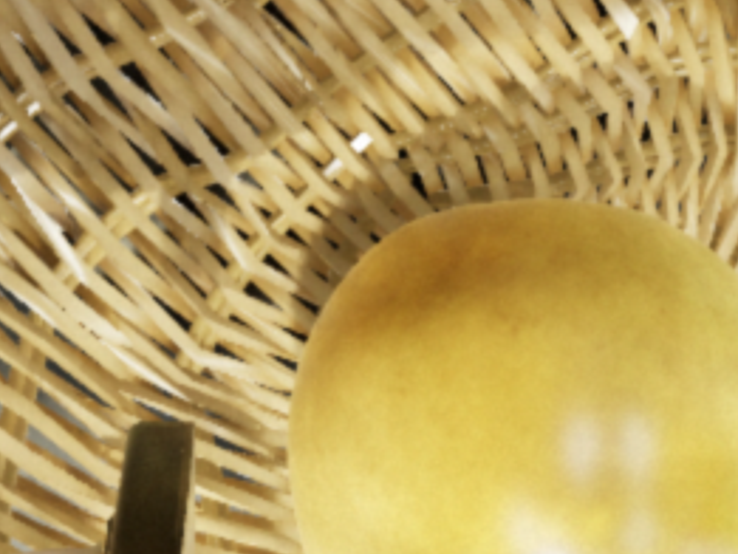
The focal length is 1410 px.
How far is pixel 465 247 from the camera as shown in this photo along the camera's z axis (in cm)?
16.6

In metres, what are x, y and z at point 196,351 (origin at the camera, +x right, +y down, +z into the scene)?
(-0.024, 0.011, 0.198)

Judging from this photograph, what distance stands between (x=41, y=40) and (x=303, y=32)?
1.23 inches

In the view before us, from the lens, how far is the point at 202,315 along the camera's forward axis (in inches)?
7.65

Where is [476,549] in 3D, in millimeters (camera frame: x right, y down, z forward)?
(12, 30, 157)

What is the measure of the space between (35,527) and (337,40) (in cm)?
7.4

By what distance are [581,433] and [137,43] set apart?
0.066 meters

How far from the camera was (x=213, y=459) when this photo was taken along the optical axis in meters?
0.200

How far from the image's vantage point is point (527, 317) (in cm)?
15.7

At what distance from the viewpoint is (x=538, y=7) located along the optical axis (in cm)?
17.7

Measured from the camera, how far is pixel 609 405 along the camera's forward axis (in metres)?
0.154

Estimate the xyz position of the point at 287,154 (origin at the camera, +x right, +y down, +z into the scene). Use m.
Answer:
(-0.011, -0.016, 0.180)

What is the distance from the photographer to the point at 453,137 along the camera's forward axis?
0.611 ft

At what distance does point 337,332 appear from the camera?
173mm

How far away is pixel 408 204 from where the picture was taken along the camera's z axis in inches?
7.55
